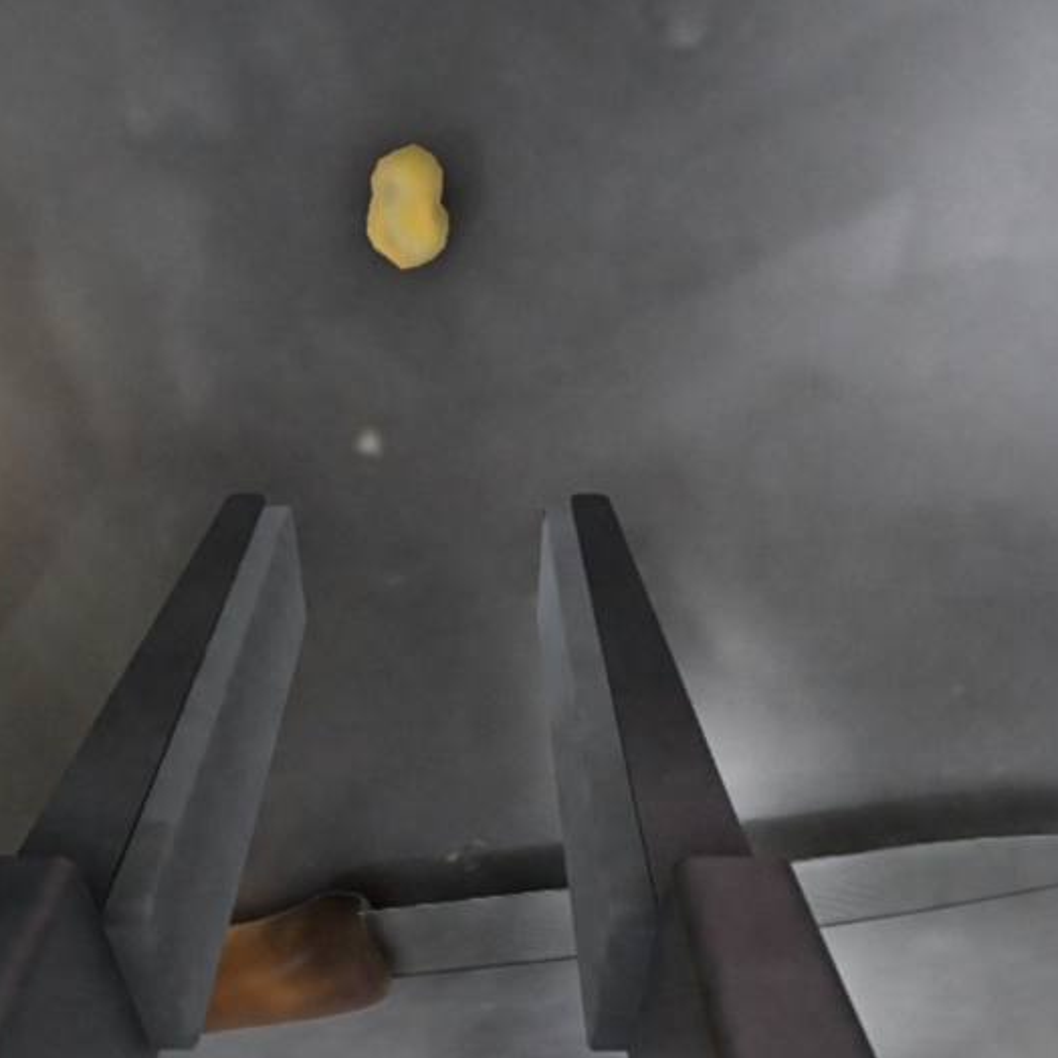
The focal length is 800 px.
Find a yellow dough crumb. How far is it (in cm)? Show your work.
Pixel: (416, 184)
Opposite edges: (407, 145), (407, 266)
Size in pixels = 266 − 145 = 121 px
Actual size ≈ 1.5 cm
Depth = focal length × actual size / size in pixels = 800 × 1.5 / 121 = 9.9 cm
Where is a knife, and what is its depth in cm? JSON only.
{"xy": [283, 976], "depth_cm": 18.8}
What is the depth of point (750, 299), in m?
0.116
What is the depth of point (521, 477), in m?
0.133
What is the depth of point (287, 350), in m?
0.121
